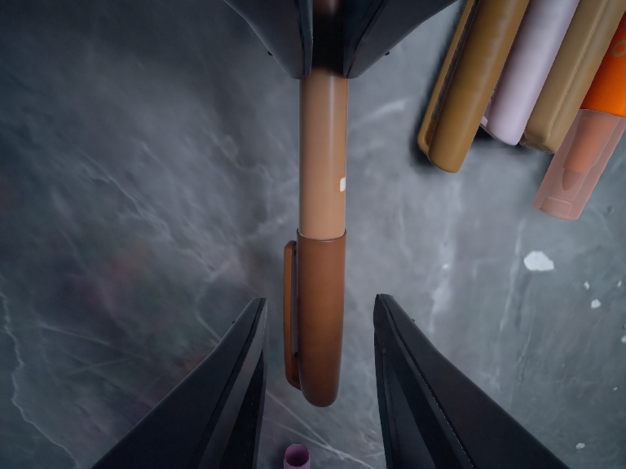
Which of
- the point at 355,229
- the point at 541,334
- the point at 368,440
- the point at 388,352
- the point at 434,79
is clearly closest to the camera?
the point at 388,352

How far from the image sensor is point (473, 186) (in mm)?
140

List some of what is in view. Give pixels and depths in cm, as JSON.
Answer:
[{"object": "tan pen cap", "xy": [574, 75], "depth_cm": 10.9}, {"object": "ochre pen cap", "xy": [488, 19], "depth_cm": 10.8}, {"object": "brown pen cap", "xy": [322, 308], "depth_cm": 10.0}]

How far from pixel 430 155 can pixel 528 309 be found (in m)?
0.088

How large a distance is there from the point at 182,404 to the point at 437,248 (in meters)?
0.112

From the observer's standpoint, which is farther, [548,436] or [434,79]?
[548,436]

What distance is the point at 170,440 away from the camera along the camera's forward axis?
0.061 metres

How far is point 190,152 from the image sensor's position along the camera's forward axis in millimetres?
133

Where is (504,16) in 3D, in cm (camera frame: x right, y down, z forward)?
(5.4, -6.2, 10.6)

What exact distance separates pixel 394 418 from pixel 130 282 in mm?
114

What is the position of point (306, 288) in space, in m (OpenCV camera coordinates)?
(-0.002, 0.014, 0.099)

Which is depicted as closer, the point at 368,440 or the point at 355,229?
the point at 355,229

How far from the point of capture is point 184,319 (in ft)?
0.528

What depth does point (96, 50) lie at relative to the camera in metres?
0.119

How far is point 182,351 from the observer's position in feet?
0.550

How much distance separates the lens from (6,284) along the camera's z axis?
153mm

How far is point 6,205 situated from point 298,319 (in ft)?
0.395

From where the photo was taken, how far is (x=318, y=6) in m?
0.073
